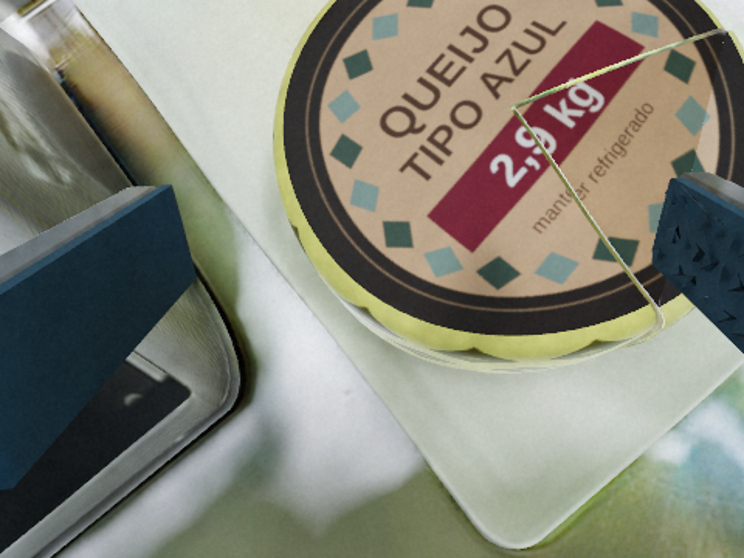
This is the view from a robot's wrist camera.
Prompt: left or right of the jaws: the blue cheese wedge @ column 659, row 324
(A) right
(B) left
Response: (A) right

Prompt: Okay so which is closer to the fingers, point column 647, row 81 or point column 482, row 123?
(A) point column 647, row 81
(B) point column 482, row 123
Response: (B) point column 482, row 123

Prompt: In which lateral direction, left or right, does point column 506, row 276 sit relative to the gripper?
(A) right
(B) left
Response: (A) right

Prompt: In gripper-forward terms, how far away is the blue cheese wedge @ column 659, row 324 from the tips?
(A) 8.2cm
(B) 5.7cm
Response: (B) 5.7cm

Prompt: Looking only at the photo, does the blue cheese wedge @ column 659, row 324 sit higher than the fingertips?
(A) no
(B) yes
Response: (A) no

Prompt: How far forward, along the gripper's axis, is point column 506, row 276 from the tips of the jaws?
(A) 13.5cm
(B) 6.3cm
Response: (B) 6.3cm

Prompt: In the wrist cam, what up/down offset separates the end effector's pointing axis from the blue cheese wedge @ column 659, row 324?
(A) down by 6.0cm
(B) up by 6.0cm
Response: (A) down by 6.0cm

